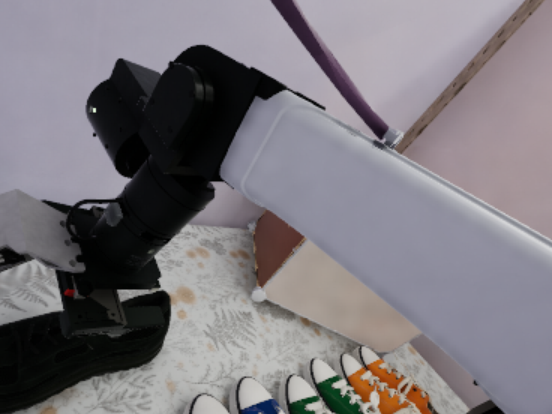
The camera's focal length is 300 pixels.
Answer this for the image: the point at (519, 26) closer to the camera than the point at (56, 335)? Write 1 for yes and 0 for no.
0
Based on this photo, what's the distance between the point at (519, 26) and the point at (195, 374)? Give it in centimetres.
121.5
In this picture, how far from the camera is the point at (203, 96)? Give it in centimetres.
16.2
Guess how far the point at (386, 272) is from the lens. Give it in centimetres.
14.3
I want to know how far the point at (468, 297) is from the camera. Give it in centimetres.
13.0
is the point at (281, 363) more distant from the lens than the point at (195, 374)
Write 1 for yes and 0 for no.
1
